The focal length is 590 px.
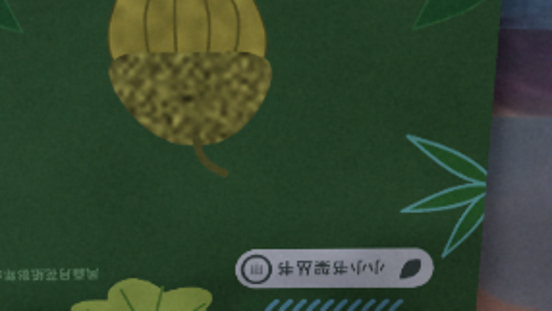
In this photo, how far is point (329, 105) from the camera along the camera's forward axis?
0.164 meters

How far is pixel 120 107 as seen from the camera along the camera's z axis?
157mm

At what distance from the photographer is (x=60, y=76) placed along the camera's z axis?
153mm

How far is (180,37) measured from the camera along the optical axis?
157 mm

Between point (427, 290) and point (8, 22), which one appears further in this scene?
point (427, 290)

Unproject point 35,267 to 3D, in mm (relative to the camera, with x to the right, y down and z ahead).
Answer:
(-68, 32, 158)

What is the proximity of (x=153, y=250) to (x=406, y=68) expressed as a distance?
0.086m

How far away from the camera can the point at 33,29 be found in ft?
0.495

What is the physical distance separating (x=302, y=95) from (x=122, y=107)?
0.161 feet

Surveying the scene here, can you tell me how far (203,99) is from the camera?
16.0 centimetres

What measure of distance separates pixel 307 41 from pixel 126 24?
0.049 meters

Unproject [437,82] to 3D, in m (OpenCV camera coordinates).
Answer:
(0.043, -0.020, 0.167)

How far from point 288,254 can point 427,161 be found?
0.047m

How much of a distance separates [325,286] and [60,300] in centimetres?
7.6

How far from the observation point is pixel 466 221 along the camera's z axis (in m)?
0.173

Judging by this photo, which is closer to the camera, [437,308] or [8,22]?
[8,22]

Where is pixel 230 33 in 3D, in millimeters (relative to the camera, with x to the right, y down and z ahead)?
(-12, -33, 158)

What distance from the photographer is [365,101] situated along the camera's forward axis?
16.5cm

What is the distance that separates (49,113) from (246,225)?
0.063 m

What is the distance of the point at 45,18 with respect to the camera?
0.151m
